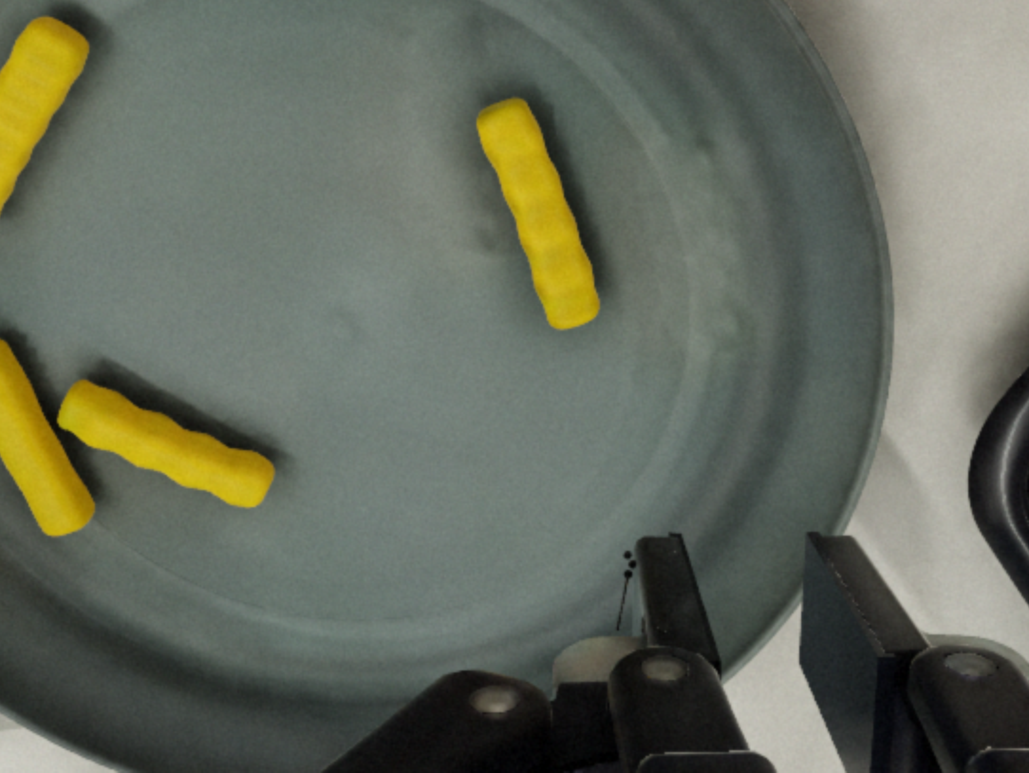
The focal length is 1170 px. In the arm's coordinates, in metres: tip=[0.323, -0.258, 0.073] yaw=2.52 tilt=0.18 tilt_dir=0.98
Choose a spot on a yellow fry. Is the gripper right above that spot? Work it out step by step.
Yellow fry: at (543, 228)
Going straight down, the gripper lands at: (658, 298)
Offset right in the picture ≈ -0.028 m
Offset up in the picture ≈ 0.022 m
Picture right, in the arm's axes = (cos(yaw), sin(yaw)) = (cos(2.52), sin(2.52)) = (-0.813, 0.582)
Picture up, in the arm's axes = (-sin(yaw), cos(yaw)) = (-0.582, -0.813)
Move = offset right × picture right + offset up × picture up = -0.028 × (-0.813, 0.582) + 0.022 × (-0.582, -0.813) = (0.010, -0.034) m
Goal = tip + move = (0.323, -0.258) + (0.010, -0.034) = (0.333, -0.292) m
Distance to move = √(0.010² + (-0.034)²) = 0.035 m
Lined up (within 0.02 m)? 0.035 ≥ 0.02, so no
